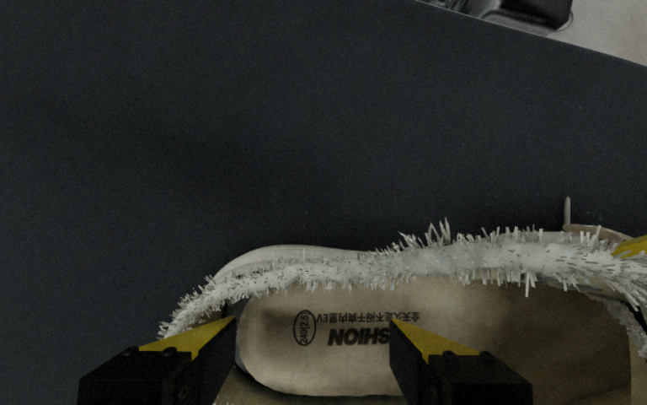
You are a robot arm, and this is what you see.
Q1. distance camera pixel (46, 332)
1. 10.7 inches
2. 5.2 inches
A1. 2

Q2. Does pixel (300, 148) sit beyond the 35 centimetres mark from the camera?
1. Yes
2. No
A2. 2

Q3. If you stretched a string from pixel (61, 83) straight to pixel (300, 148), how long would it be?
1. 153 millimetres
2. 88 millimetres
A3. 1

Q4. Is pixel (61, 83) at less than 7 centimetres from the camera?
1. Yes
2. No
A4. 2

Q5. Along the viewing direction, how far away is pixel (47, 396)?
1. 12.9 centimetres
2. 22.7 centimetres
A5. 1

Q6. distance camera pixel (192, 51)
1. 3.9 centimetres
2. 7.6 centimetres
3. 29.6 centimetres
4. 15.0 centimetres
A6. 4

